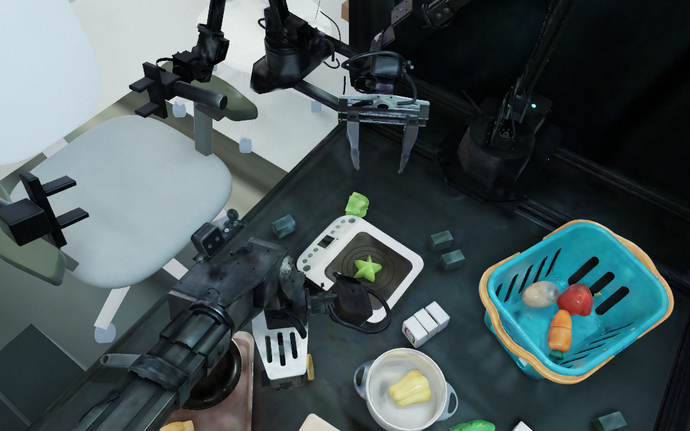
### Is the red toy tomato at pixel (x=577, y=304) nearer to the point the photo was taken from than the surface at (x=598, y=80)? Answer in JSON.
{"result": true}

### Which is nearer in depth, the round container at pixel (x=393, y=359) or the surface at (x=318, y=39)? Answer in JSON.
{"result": "round container at pixel (x=393, y=359)"}

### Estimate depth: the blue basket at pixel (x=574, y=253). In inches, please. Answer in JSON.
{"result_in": 31}

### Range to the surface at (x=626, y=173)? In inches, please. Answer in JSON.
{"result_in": 38}

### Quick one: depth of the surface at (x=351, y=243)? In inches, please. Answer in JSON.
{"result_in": 33}

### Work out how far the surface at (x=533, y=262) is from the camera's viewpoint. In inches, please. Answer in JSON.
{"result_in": 30}

